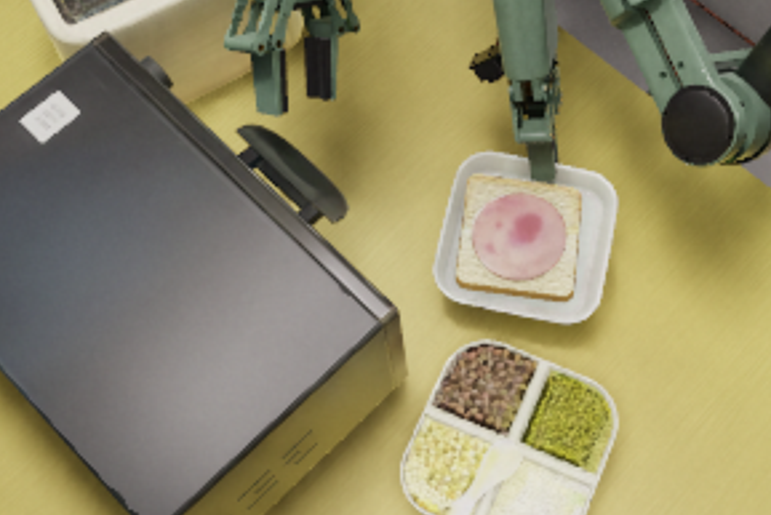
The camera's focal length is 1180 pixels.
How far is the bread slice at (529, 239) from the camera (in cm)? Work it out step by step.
Actual size ≈ 10.7 cm
Edges: (461, 230), (578, 246)
Size in the image = √((578 - 461)² + (246 - 230)²) = 118 px
Depth = focal length · actual size / size in the image = 1180 · 10.7 / 118 = 107.0 cm
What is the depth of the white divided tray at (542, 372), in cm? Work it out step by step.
Actual size ≈ 16.3 cm
Edges: (424, 412), (597, 486)
Size in the image = √((597 - 424)² + (486 - 412)²) = 188 px
Depth = focal length · actual size / size in the image = 1180 · 16.3 / 188 = 102.3 cm
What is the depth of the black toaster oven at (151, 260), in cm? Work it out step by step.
Actual size ≈ 37.8 cm
Edges: (10, 103), (325, 453)
Size in the image = √((325 - 10)² + (453 - 103)²) = 471 px
Depth = focal length · actual size / size in the image = 1180 · 37.8 / 471 = 94.7 cm
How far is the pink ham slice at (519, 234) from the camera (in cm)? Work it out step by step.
Actual size ≈ 8.8 cm
Edges: (485, 269), (551, 203)
Size in the image = √((551 - 485)² + (269 - 203)²) = 93 px
Depth = focal length · actual size / size in the image = 1180 · 8.8 / 93 = 111.7 cm
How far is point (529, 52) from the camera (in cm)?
98.5
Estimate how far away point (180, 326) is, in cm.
87.8
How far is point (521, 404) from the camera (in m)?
1.042
